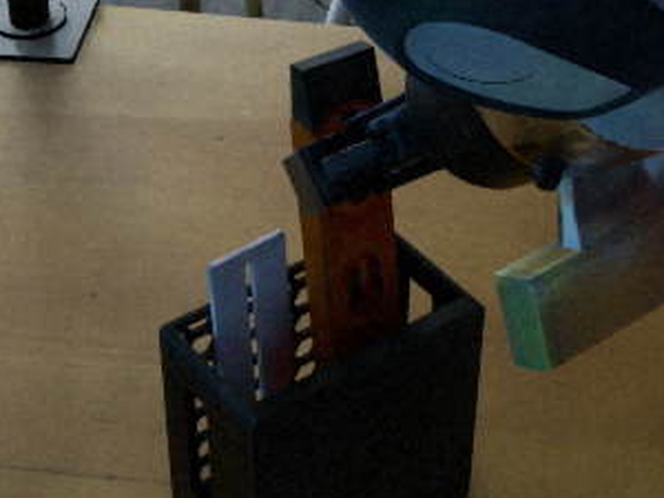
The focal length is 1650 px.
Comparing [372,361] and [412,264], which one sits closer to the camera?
[372,361]

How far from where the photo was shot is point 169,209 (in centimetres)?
105.8

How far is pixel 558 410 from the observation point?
0.923 meters

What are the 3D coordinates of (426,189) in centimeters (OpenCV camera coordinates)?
(6.1, -3.9, 107.5)

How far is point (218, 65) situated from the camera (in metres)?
1.183

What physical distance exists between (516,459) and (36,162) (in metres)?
0.393

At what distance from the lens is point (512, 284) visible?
0.592 meters

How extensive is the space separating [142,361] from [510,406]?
0.211 m

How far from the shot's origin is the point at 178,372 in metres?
0.777

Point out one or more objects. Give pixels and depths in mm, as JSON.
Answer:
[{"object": "white bracket", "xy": [231, 344], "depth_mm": 782}]

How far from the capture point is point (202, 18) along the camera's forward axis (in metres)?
1.229

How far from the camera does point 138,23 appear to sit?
4.015 feet

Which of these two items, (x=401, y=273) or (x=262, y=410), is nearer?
(x=262, y=410)

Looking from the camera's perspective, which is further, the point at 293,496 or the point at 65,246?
the point at 65,246

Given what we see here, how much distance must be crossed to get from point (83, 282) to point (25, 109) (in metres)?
0.187

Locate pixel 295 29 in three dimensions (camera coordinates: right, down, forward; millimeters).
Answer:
(-27, -161, 1219)

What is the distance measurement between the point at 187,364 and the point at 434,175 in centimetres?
36.3

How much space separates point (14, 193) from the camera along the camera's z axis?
1.069m
